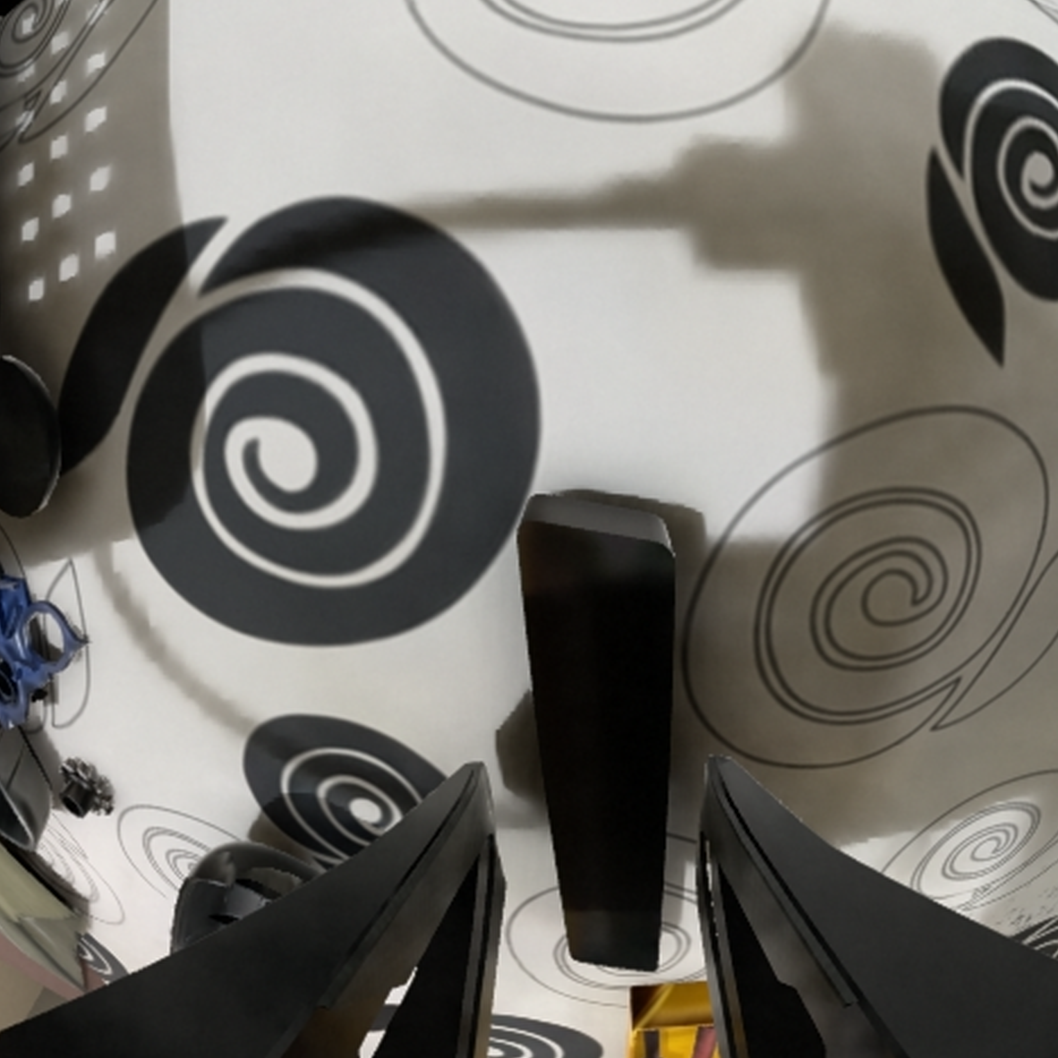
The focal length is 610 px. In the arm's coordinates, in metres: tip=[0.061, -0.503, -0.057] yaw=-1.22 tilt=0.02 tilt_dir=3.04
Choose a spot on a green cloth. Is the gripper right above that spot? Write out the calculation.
Green cloth: at (60, 932)
Spot straight below the gripper: (592, 758)
Offset right in the picture: about -0.237 m
Offset up in the picture: about -0.136 m
Picture right, in the arm's axes = (cos(yaw), sin(yaw)) = (cos(-1.22), sin(-1.22)) = (0.344, -0.939)
Picture up, in the arm's axes = (-sin(yaw), cos(yaw)) = (0.939, 0.344)
Move = offset right * picture right + offset up * picture up = -0.237 * (0.344, -0.939) + (-0.136) * (0.939, 0.344) = (-0.209, 0.176) m
New position = tip + move = (0.061, -0.503) + (-0.209, 0.176) = (-0.148, -0.327) m
Length of the move = sqrt((-0.209)^2 + 0.176^2) = 0.273 m
Lined up (within 0.02 m)? 0.273 >= 0.02, so no
